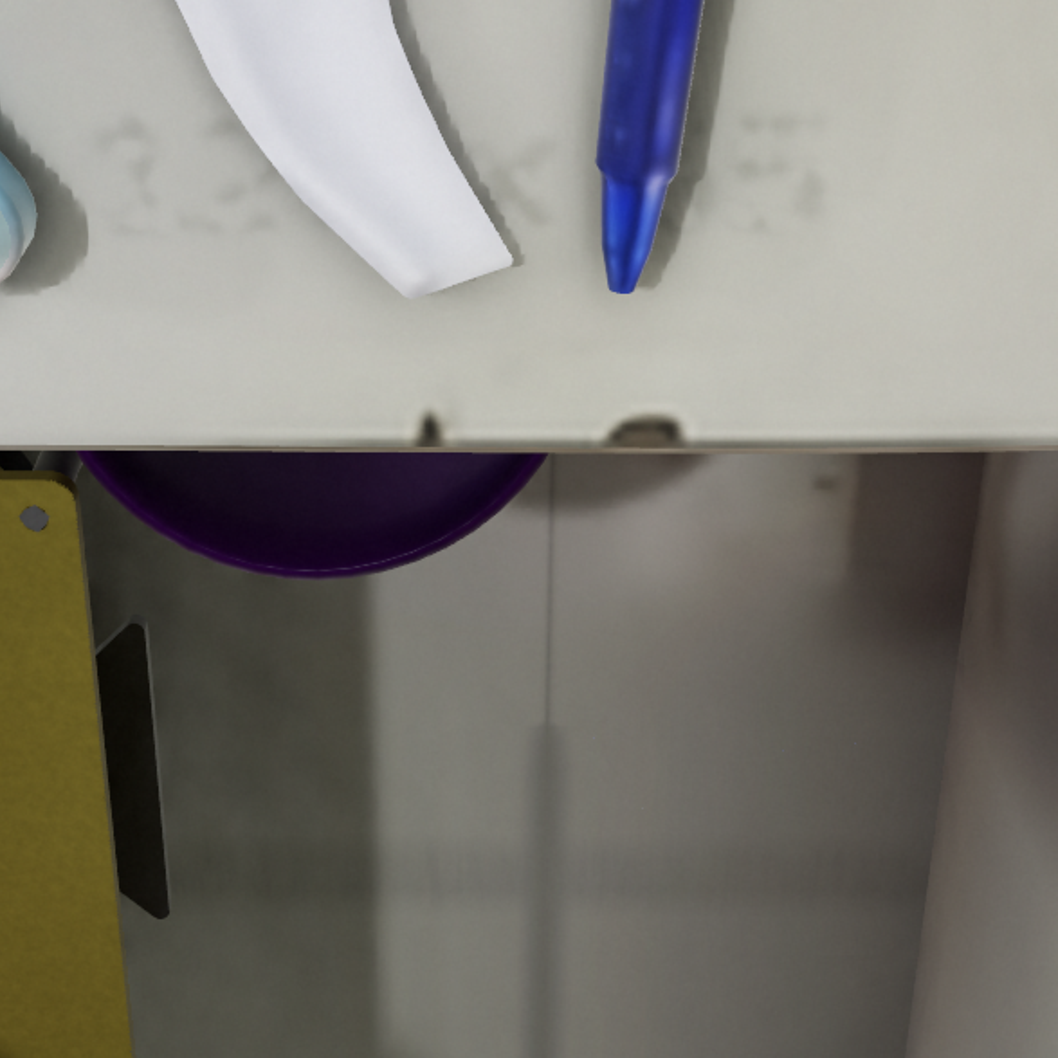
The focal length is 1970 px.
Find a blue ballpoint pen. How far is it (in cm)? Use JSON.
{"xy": [646, 143], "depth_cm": 26.6}
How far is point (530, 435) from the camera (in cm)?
29.8
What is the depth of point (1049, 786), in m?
1.042
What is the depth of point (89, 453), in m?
0.881
